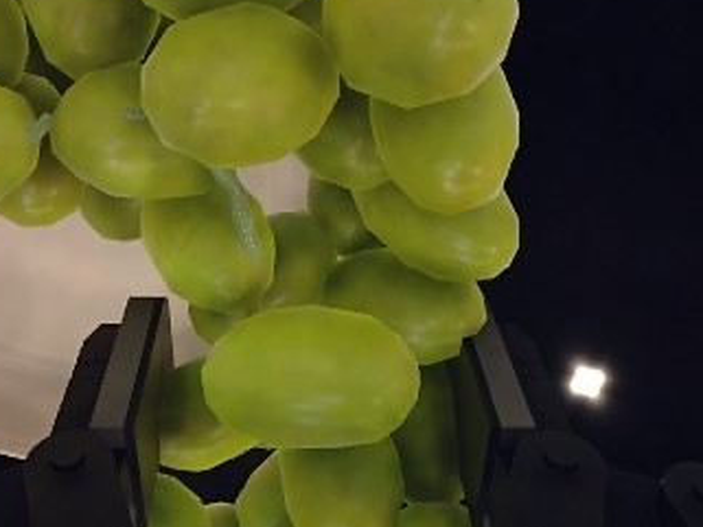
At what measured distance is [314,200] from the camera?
0.491 feet

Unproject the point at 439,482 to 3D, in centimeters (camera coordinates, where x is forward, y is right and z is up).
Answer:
(14.2, 1.5, -3.7)

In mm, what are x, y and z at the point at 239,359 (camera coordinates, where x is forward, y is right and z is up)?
(112, -16, -13)

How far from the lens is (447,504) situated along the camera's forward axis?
0.139 meters

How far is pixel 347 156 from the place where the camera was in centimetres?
12.4

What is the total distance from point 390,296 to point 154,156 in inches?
1.89

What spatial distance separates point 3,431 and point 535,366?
0.224m

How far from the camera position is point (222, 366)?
0.114 meters

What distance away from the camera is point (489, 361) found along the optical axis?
0.134 m

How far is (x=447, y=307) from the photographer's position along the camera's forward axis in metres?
0.138

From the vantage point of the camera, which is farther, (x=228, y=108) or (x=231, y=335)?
(x=231, y=335)

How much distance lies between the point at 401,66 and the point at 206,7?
29 millimetres

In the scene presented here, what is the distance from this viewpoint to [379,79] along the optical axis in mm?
92

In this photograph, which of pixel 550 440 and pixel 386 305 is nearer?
pixel 550 440

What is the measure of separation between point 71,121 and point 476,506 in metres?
0.084

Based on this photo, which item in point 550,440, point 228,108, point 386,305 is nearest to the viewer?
point 228,108

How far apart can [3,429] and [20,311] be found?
0.044 metres

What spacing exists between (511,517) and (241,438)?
0.186ft

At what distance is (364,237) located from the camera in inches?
5.78

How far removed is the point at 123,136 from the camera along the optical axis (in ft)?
0.354

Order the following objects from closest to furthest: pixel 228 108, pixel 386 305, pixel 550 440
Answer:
pixel 228 108
pixel 550 440
pixel 386 305

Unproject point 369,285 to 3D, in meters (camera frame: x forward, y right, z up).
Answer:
(0.140, 0.003, -0.004)

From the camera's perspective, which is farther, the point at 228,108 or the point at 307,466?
the point at 307,466
